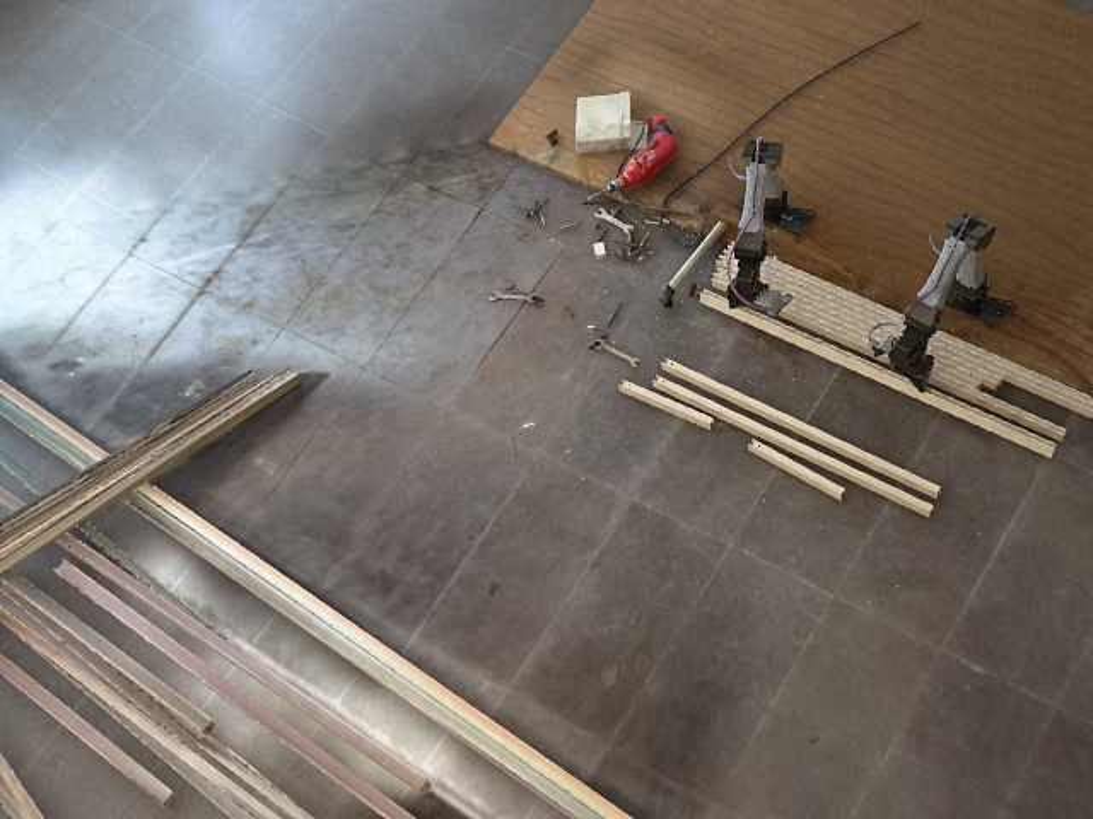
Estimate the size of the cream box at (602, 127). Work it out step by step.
Physical size ≈ 17.4 cm
Edge pixels: (602, 95), (602, 151)
Size in pixels = 151 - 95 = 56 px
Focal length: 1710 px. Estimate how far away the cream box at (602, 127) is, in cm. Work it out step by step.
Distance from the camera = focal length · physical size / size in pixels = 1710 · 17.4 / 56 = 531.3 cm
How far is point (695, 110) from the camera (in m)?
5.100
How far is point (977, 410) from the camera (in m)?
4.424
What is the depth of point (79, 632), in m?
4.475
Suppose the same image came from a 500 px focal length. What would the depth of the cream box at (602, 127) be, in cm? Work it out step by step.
Distance from the camera = focal length · physical size / size in pixels = 500 · 17.4 / 56 = 155.4 cm
